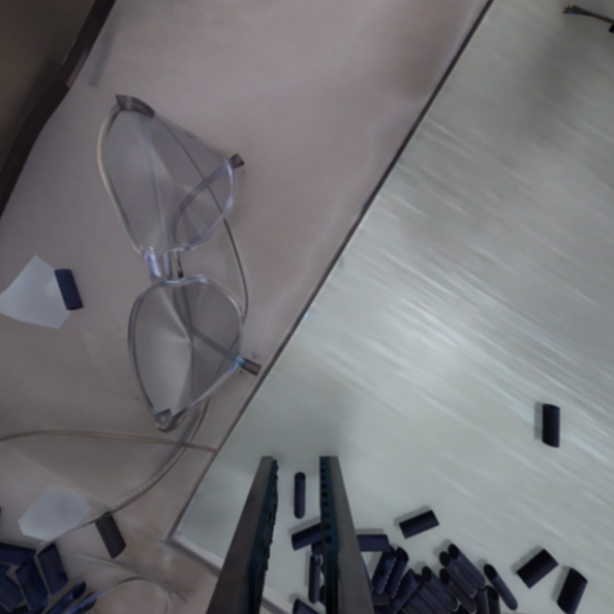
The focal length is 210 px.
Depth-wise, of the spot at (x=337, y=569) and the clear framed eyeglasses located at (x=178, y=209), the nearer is the spot at (x=337, y=569).
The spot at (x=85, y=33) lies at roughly 104 mm from the camera.
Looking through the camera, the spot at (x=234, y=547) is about 67 mm away.
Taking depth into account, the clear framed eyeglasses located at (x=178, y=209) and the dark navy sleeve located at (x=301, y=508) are 162 mm apart.
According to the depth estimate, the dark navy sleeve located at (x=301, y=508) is 114 mm from the camera.
